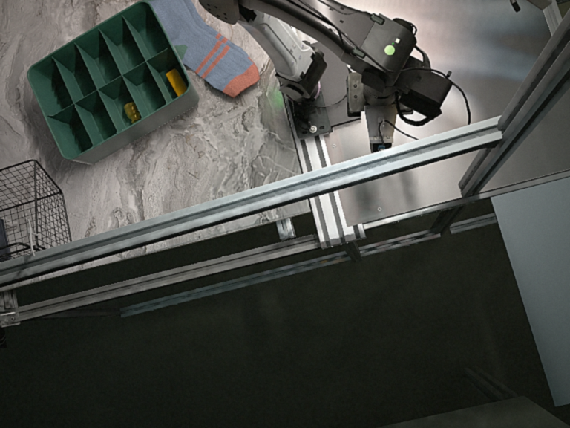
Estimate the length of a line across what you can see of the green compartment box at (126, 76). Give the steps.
True size ≈ 30.7 cm
Opposite edges: (46, 122), (175, 48)
Size in the image = sqrt((175 - 46)^2 + (122 - 48)^2) = 149 px
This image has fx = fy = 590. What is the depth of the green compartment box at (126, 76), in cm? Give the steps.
Distance from the camera = focal length * true size / size in the image = 590 * 30.7 / 149 = 121.6 cm
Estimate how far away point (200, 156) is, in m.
1.236
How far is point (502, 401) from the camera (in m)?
1.171
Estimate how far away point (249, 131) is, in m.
1.226
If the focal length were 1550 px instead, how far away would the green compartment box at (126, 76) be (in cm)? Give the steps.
Distance from the camera = focal length * true size / size in the image = 1550 * 30.7 / 149 = 319.4 cm
